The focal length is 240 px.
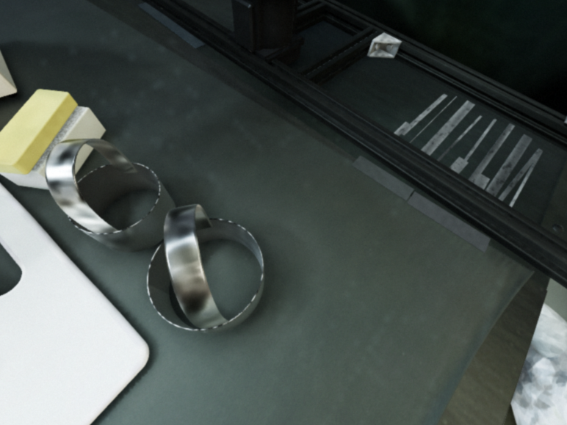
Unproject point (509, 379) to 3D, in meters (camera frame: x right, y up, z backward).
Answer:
(0.144, -0.106, -0.147)

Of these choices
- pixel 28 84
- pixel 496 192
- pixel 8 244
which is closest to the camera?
pixel 8 244

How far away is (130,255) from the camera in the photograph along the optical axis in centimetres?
16.9

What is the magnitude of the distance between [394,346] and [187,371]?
12.8 cm

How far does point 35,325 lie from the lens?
0.138m

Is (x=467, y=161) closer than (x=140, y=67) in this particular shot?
Yes

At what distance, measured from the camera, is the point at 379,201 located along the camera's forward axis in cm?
20.5

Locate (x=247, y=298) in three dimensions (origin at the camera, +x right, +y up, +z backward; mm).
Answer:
(-23, -58, -160)

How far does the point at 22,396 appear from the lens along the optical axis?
4.84 inches

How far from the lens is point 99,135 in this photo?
0.216 meters

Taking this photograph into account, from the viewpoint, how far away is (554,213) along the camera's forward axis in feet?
0.686

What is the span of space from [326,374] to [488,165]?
0.816ft

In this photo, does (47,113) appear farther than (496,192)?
No

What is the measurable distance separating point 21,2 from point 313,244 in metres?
0.484

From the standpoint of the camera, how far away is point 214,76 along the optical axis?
27.4 cm

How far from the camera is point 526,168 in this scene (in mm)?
236

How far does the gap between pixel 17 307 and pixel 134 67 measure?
0.828ft
